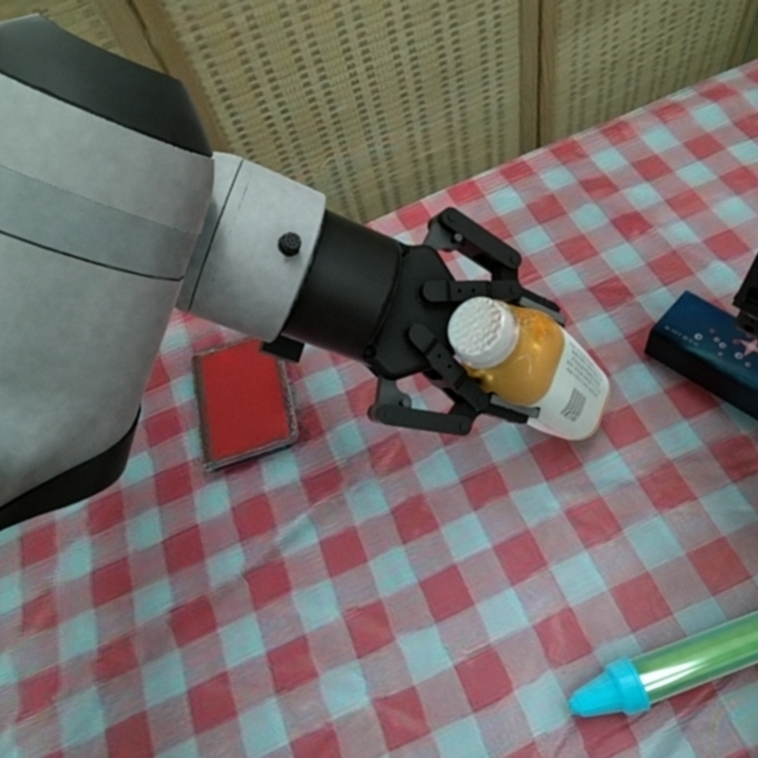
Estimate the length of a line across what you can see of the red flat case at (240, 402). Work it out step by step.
Real size ≈ 8.6 cm
Edge pixels: (196, 413), (289, 392)
Size in the image = sqrt((289 - 196)^2 + (413 - 392)^2) = 95 px
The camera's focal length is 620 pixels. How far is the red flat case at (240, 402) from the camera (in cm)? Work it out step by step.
Distance from the camera = focal length * real size / size in the image = 620 * 8.6 / 95 = 56.1 cm
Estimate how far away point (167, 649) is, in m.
0.46
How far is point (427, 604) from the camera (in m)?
0.45
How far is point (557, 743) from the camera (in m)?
0.39
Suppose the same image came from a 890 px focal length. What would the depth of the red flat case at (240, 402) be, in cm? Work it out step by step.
Distance from the camera = focal length * real size / size in the image = 890 * 8.6 / 95 = 80.6 cm
